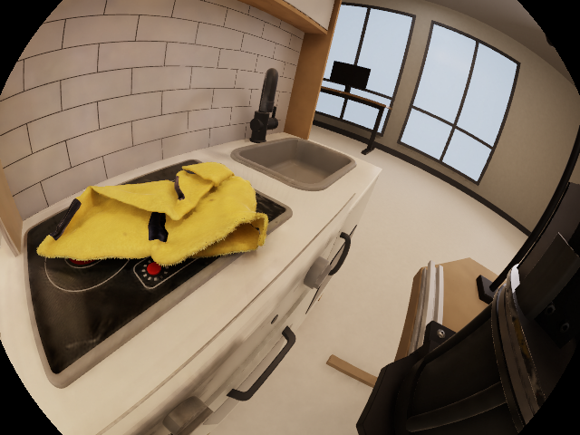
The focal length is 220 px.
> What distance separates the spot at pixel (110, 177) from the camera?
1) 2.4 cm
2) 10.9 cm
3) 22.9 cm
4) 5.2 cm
3)
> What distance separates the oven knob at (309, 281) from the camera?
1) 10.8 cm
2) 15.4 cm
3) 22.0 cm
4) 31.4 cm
3)
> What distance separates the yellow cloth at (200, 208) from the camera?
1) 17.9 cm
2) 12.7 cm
1)
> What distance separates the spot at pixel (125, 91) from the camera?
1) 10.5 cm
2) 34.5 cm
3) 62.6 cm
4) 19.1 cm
4)
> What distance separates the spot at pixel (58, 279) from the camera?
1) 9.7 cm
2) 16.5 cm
1)
